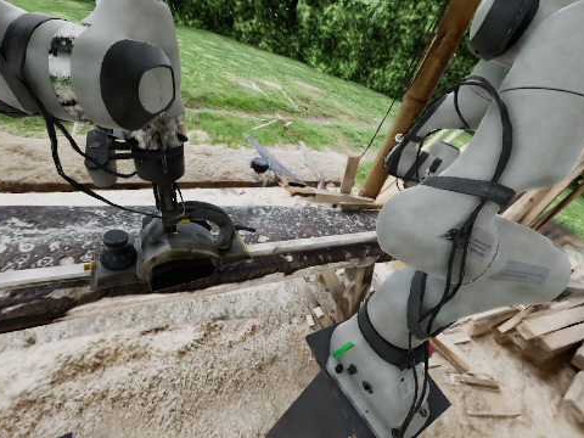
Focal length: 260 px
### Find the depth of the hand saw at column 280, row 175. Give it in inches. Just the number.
40.6

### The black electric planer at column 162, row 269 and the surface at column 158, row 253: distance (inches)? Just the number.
1.2

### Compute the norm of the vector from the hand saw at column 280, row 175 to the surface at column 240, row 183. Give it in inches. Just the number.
6.4

